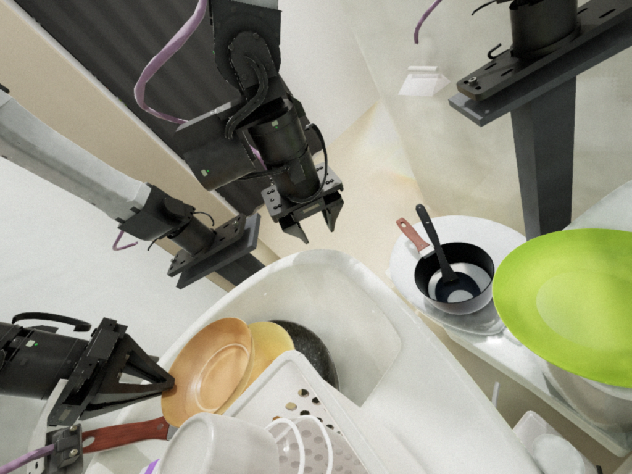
I'd like to know which is nearer the camera: the black cooking utensil at pixel (449, 277) or the spot at (482, 213).
The black cooking utensil at pixel (449, 277).
I'd like to know which is nearer the camera: the spot at (90, 212) or the spot at (477, 408).
The spot at (477, 408).
I'd like to know which is nearer the camera: the spot at (599, 341) or the spot at (24, 184).
The spot at (599, 341).
